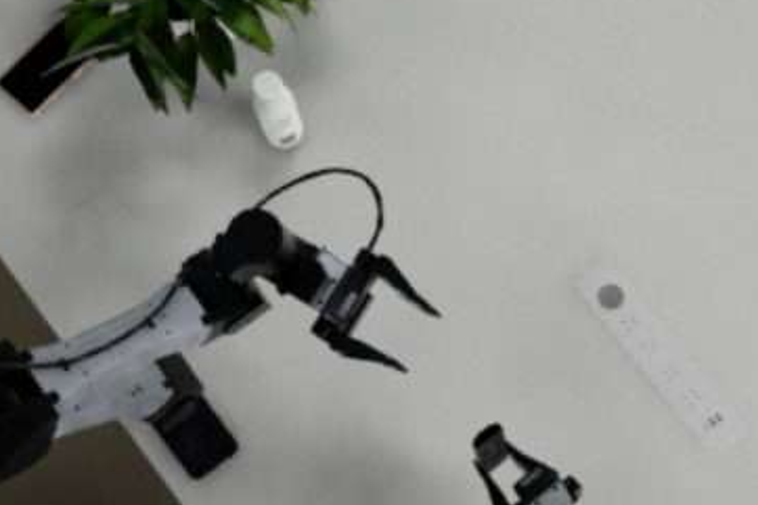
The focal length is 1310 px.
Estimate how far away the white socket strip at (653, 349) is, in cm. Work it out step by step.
Real size ≈ 28.7 cm
Endpoints: (589, 270), (730, 445)
Apparent size = √((730 - 589)² + (445 - 270)²) = 225 px
Depth = focal length × real size / apparent size = 1310 × 28.7 / 225 = 167.1 cm
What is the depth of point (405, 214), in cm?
169.9
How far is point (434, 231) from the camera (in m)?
1.696
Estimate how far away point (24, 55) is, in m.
1.708
